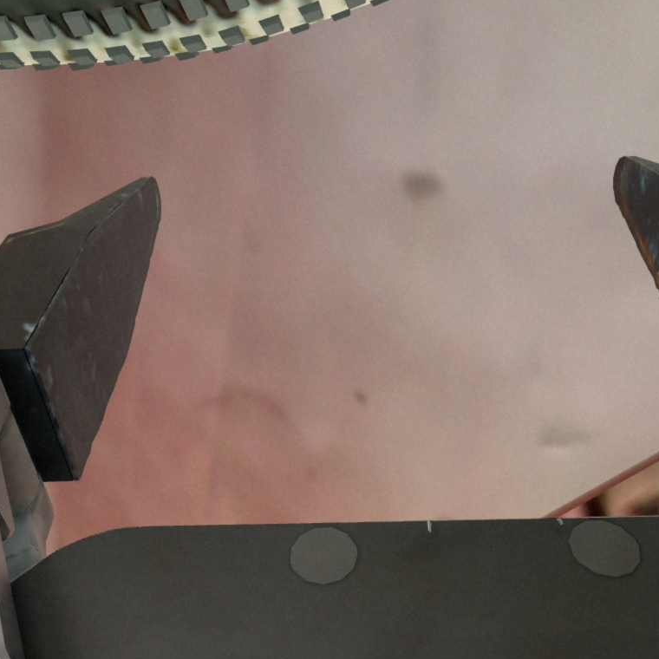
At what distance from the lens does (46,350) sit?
7.7 cm

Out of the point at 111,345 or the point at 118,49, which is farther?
the point at 118,49

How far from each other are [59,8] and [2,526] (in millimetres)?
177

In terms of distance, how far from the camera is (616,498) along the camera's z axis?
0.277 meters

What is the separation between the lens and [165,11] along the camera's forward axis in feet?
0.633

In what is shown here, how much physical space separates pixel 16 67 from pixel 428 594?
0.738 ft

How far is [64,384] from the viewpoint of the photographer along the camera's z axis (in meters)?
0.082

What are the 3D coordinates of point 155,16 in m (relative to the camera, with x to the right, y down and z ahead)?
(-0.048, -0.086, 0.193)

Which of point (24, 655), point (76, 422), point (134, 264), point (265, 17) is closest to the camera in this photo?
point (24, 655)

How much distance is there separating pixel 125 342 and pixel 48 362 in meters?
0.027

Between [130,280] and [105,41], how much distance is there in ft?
0.405

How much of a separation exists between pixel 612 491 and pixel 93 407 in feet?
0.798

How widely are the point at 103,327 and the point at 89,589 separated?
54 mm

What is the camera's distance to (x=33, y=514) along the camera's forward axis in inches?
2.99

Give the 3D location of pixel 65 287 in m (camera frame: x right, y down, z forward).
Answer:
(-0.031, -0.005, 0.083)

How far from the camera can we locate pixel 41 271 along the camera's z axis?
86 mm

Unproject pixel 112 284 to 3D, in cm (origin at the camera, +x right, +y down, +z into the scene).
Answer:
(-3.1, -0.6, 10.0)

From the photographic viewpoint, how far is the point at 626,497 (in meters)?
0.274

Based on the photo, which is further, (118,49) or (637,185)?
(118,49)

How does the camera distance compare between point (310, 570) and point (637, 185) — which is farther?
point (637, 185)

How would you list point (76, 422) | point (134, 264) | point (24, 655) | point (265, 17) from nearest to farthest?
point (24, 655) < point (76, 422) < point (134, 264) < point (265, 17)

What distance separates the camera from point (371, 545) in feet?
0.161

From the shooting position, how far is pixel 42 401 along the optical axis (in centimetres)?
7.8
